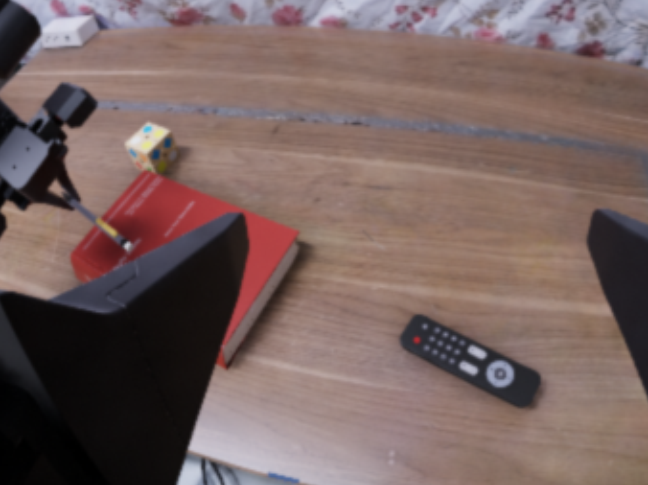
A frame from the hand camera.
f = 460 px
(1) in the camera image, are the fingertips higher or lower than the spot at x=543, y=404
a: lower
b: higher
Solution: b
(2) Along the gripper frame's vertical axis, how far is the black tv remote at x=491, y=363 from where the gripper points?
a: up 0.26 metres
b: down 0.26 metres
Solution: b
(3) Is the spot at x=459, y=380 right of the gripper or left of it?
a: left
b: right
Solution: b
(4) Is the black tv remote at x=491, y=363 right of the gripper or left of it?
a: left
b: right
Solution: b
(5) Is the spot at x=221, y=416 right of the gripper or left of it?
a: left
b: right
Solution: a
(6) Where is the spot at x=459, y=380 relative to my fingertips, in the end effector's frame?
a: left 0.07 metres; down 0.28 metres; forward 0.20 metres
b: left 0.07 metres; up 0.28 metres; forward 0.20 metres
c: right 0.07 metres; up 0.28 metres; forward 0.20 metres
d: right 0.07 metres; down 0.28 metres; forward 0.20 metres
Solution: d
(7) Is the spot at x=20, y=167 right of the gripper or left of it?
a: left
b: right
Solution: a
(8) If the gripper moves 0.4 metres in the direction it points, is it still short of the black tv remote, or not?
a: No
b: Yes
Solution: a
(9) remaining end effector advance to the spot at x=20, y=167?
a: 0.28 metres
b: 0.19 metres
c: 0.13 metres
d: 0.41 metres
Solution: b
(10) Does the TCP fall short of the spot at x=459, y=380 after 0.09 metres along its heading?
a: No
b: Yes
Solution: b
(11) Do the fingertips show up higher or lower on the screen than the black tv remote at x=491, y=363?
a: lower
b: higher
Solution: b
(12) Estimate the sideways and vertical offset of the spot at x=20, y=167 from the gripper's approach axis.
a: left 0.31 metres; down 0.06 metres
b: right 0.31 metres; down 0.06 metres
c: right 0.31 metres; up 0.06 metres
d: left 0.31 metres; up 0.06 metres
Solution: a
